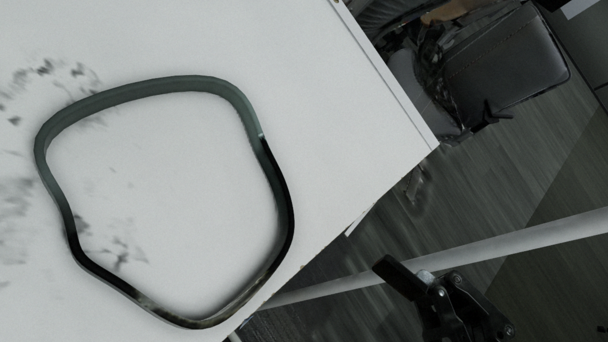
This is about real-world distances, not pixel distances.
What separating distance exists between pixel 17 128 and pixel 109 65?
4.5 centimetres

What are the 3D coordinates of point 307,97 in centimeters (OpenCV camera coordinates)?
(0.2, -4.3, 21.5)

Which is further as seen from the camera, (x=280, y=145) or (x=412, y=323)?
(x=412, y=323)

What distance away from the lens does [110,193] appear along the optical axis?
14.3cm

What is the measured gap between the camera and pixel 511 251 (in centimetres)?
57.5

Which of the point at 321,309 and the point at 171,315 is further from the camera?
the point at 321,309

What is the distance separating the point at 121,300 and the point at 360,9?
1.425 metres

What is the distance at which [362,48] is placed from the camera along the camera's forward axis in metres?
0.258

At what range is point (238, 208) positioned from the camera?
168 mm

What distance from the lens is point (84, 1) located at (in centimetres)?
16.7

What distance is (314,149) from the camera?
204mm

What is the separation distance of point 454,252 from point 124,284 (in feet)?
2.060

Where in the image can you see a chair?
(427, 76)

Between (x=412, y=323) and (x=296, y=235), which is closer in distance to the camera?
(x=296, y=235)

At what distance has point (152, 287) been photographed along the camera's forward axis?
0.454ft

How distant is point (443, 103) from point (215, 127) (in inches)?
78.16

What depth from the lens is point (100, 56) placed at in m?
0.161

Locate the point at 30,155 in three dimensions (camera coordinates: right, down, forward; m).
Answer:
(-0.100, -0.006, 0.134)
